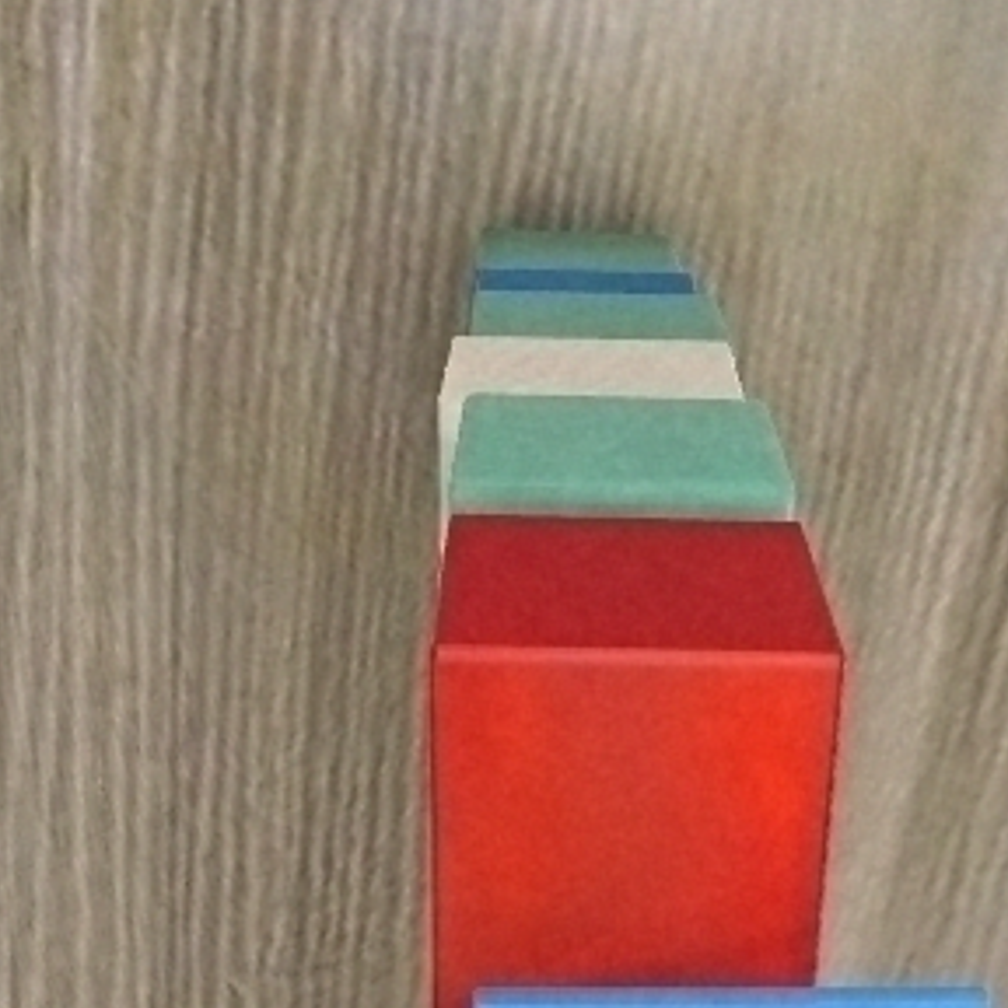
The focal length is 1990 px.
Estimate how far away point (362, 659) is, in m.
0.33
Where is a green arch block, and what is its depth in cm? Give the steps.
Position in the image: (624, 432)
Endpoints: (455, 454), (783, 458)
Apparent size = √((783 − 455)² + (458 − 454)²) = 328 px
Actual size ≈ 2.8 cm
Depth = focal length × actual size ÷ apparent size = 1990 × 2.8 ÷ 328 = 17.0 cm
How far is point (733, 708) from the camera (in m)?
0.14
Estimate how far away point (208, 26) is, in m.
0.29
